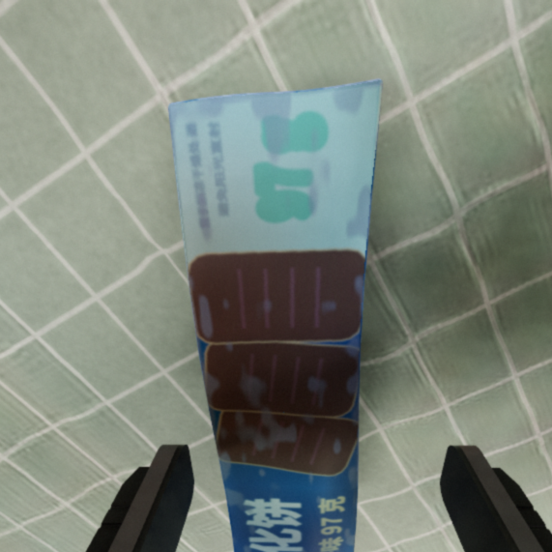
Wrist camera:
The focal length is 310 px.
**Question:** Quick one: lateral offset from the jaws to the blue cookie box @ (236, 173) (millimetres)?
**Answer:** Left: 21 millimetres

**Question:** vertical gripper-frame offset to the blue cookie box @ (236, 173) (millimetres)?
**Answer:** Up: 84 millimetres

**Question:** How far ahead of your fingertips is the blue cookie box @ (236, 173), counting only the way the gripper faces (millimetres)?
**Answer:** About 7 millimetres

